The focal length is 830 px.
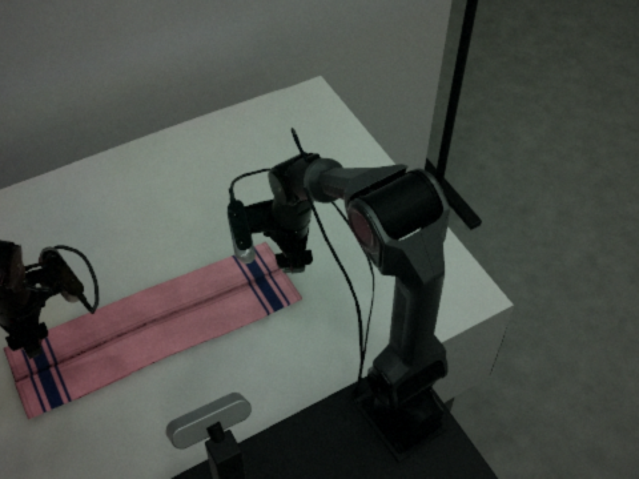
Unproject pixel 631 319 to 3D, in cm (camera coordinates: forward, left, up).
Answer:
(228.0, -87.1, -22.5)

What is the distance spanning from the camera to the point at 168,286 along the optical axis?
4.679ft

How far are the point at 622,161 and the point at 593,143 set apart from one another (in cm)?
11.5

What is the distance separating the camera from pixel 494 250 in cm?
242.3

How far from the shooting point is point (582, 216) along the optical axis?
8.227 ft

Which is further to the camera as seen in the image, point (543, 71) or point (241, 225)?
point (543, 71)

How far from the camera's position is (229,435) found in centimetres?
87.8

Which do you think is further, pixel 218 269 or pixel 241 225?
pixel 218 269

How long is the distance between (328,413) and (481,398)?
3.334 feet

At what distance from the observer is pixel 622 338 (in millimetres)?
2243

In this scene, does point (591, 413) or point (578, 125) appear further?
point (578, 125)

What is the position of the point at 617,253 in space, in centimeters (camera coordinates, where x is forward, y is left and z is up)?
(242.2, -88.1, -4.1)

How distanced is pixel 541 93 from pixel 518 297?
0.871 meters

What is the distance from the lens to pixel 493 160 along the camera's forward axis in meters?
2.646

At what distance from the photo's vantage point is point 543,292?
233.5 centimetres

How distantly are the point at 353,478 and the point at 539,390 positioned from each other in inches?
44.36

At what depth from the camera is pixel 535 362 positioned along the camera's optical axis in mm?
2195
